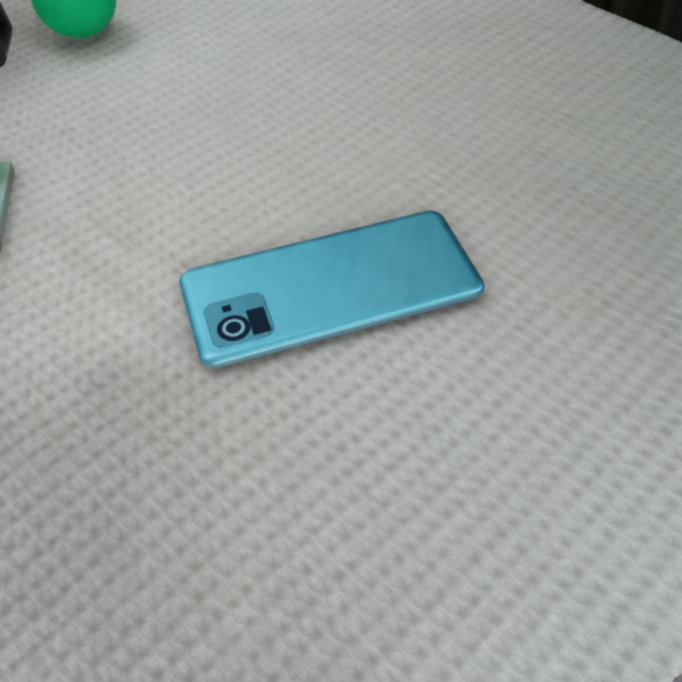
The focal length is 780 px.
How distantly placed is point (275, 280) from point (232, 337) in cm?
4.7

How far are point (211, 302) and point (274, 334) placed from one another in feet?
0.143

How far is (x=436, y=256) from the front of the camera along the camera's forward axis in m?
0.450

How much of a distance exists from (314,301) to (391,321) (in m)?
0.044

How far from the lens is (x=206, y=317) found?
0.424m

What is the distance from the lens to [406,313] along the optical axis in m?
0.426

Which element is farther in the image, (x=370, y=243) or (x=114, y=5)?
(x=114, y=5)

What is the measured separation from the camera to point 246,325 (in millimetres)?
419

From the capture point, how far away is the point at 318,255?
1.488ft

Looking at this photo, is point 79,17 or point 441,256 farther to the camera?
point 79,17

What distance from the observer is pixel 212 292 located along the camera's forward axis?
1.434 feet

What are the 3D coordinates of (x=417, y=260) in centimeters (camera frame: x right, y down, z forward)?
(4.4, -4.6, 44.8)

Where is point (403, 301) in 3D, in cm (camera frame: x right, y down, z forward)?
(3.4, -2.2, 42.9)

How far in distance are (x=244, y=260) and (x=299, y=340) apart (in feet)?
0.226

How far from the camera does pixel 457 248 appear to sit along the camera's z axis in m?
0.454

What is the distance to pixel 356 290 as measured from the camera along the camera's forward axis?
0.435 m
